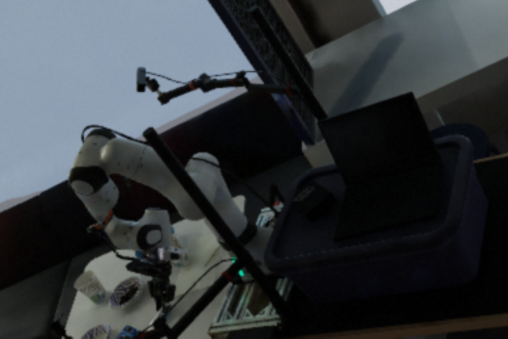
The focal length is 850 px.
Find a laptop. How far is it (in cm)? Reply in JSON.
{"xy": [402, 195], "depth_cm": 229.6}
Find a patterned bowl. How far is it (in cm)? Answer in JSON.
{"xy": [113, 297], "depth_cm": 314.9}
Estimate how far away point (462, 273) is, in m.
2.206
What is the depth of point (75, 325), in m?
3.183
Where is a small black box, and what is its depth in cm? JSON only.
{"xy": [317, 205], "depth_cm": 242.8}
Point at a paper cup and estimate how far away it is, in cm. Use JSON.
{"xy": [84, 281], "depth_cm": 322.8}
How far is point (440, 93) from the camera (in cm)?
307.1
